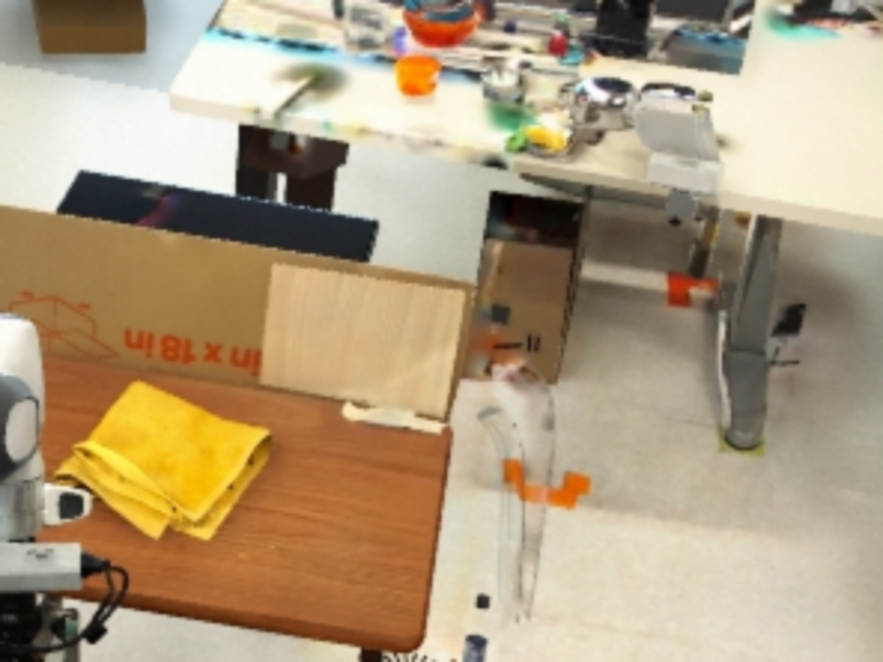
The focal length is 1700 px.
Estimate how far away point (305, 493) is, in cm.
177.7
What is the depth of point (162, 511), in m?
1.722
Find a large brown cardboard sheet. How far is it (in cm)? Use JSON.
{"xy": [189, 299], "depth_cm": 190.3}
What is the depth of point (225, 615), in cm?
163.4
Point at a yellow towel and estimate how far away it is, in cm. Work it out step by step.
Location: (180, 484)
Opposite edges: (98, 424), (238, 498)
Size in pixels = √((238 - 98)² + (498 - 424)²) = 158 px
Real size ≈ 17.1 cm
Depth = focal length × real size / size in pixels = 1700 × 17.1 / 158 = 184.0 cm
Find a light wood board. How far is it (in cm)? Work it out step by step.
Location: (326, 335)
Opposite edges: (265, 327), (455, 355)
Size in pixels = √((455 - 265)² + (355 - 327)²) = 192 px
Real size ≈ 21.5 cm
Depth = focal length × real size / size in pixels = 1700 × 21.5 / 192 = 190.4 cm
